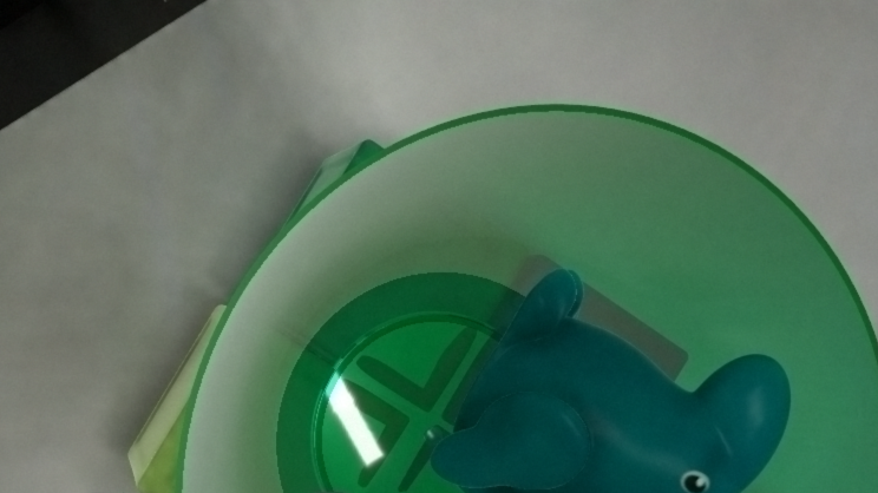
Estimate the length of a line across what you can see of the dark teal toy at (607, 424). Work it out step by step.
True size ≈ 6.5 cm
Edge pixels: (485, 364), (743, 491)
Size in pixels = √((743 - 485)² + (491 - 364)²) = 288 px
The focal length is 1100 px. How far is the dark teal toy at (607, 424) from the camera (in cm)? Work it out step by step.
Depth = focal length × true size / size in pixels = 1100 × 6.5 / 288 = 24.8 cm
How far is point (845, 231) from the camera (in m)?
0.377
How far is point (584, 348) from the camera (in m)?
0.255
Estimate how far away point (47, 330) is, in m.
0.330
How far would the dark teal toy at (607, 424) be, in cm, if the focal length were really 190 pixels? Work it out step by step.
Depth = focal length × true size / size in pixels = 190 × 6.5 / 288 = 4.3 cm
